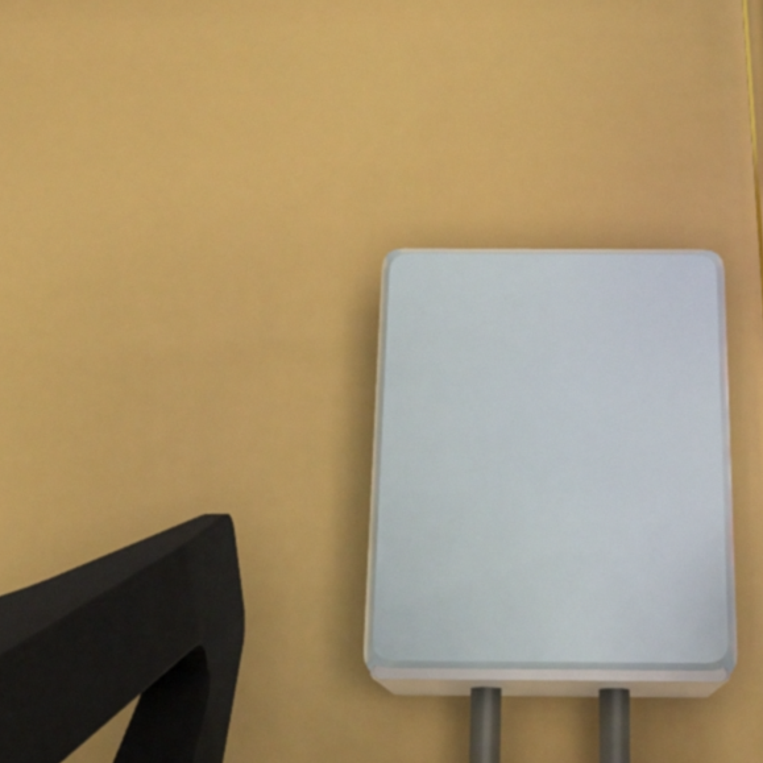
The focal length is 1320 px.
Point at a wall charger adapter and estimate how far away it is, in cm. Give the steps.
Position in the image: (500, 423)
Edges: (369, 542), (733, 543)
Apparent span = sqrt((733 - 369)^2 + (543 - 542)^2) = 364 px
Actual span ≈ 4.5 cm
Distance = focal length * actual span / apparent span = 1320 * 4.5 / 364 = 16.3 cm
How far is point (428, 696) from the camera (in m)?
0.183
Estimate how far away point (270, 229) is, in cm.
20.4
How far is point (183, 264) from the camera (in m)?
0.202
